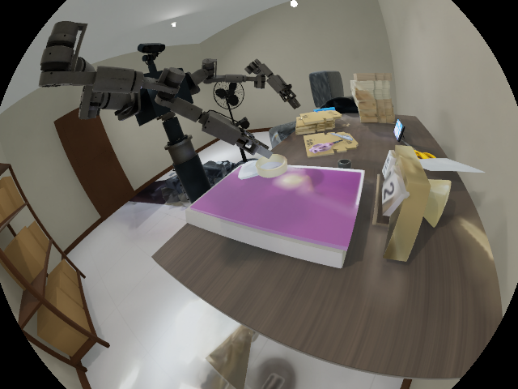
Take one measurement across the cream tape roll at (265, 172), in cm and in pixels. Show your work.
Actual span: about 8.8 cm
Opposite edges: (256, 169), (287, 162)
Span in pixels = sqrt((287 - 256)^2 + (169 - 162)^2) = 32 px
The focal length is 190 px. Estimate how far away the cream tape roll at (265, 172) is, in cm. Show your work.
Depth = focal length * actual span / span in pixels = 190 * 8.8 / 32 = 52.3 cm
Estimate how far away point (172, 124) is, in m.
0.824
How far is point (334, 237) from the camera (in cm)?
28.6
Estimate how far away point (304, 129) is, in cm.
93.3
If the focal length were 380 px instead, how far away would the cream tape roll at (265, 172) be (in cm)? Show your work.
Depth = focal length * actual span / span in pixels = 380 * 8.8 / 32 = 104.5 cm
